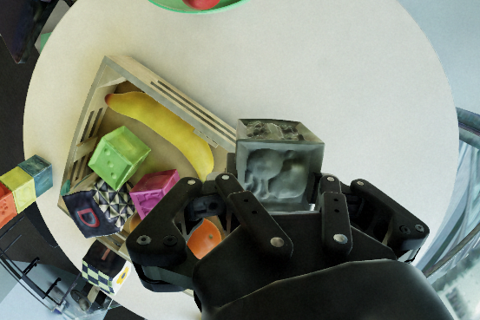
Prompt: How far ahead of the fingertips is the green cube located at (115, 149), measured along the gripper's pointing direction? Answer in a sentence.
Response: That'd be 7.3 centimetres.

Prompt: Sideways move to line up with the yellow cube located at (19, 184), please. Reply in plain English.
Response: For the yellow cube located at (19, 184): 39.7 centimetres to the left.

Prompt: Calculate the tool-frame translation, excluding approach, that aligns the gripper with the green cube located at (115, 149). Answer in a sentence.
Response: Aligning the claw with the green cube located at (115, 149) in the end effector's frame takes 17.0 centimetres to the left and 1.7 centimetres down.

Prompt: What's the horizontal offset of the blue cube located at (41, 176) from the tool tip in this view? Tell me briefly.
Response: Probably 39.2 centimetres to the left.

